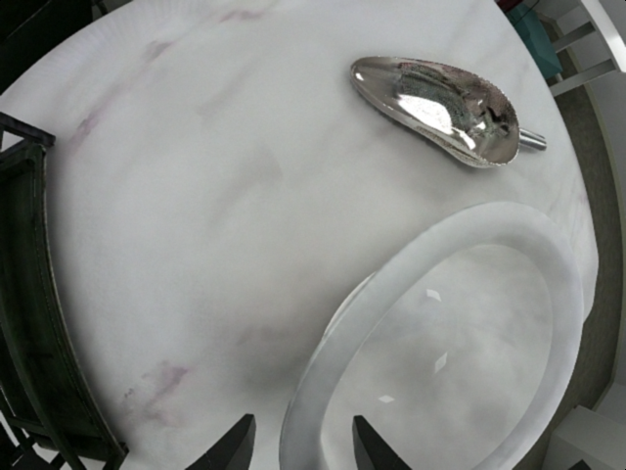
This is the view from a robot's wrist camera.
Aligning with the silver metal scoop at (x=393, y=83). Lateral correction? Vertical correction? 84 mm to the right, then 220 mm up
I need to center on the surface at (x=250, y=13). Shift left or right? left
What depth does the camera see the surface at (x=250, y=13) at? 206 mm
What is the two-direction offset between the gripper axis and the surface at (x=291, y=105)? 14 mm to the left, then 185 mm up
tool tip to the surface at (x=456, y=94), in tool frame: 159 mm to the right, then 221 mm up, then 160 mm forward
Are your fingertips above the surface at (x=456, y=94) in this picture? no
